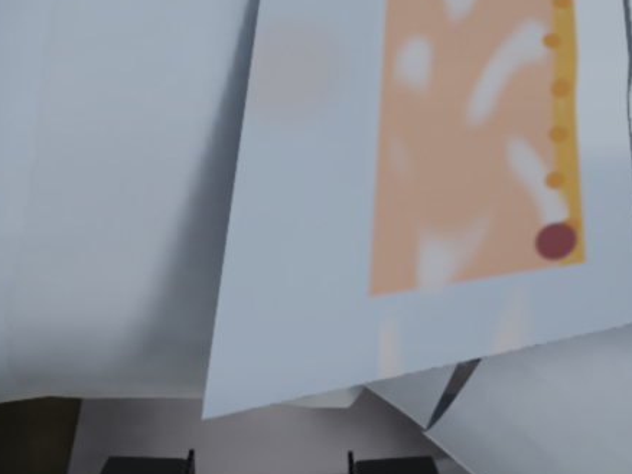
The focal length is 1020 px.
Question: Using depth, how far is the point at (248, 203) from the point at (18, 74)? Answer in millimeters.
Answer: Around 53 millimeters.

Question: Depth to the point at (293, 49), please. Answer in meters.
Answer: Around 0.151 meters.

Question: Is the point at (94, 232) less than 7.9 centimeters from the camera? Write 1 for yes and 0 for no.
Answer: 0

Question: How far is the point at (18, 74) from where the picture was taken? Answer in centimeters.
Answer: Around 16.6 centimeters.

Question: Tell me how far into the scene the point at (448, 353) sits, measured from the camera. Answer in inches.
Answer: Around 5.2 inches.

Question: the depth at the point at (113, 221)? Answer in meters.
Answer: Around 0.168 meters.

